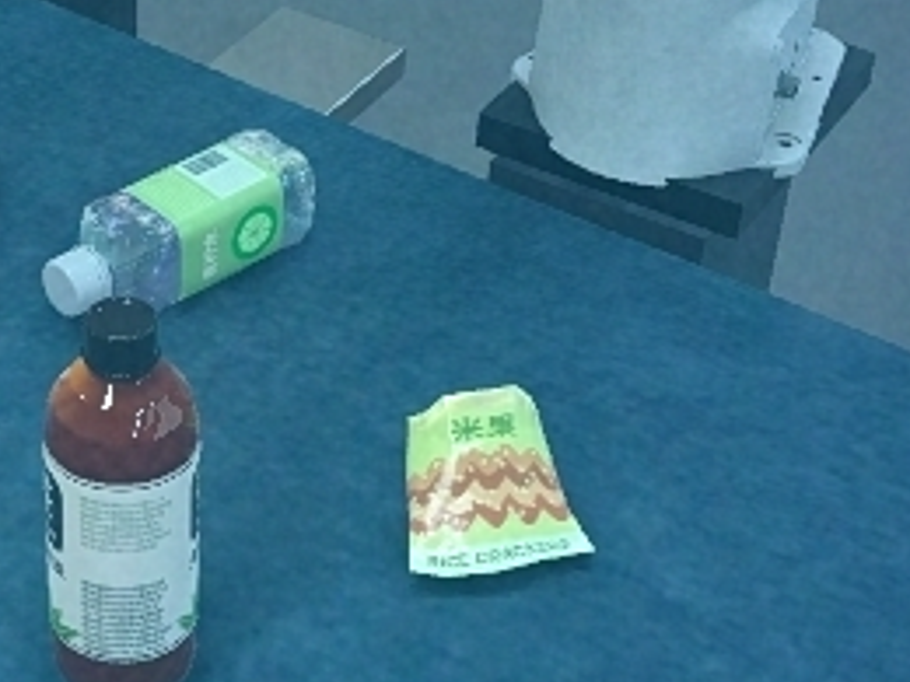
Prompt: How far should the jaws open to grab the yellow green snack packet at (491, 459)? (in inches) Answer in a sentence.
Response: Side to side, the width of the yellow green snack packet at (491, 459) is about 2.9 in.

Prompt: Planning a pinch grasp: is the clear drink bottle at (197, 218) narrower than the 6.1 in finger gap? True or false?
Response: true

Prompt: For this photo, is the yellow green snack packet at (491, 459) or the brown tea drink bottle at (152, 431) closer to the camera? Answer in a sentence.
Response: Comparing the yellow green snack packet at (491, 459) and the brown tea drink bottle at (152, 431), the smaller distance from the camera belongs to the brown tea drink bottle.

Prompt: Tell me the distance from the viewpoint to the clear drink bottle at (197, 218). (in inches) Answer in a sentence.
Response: From the lens, the clear drink bottle at (197, 218) is about 50.0 in away.

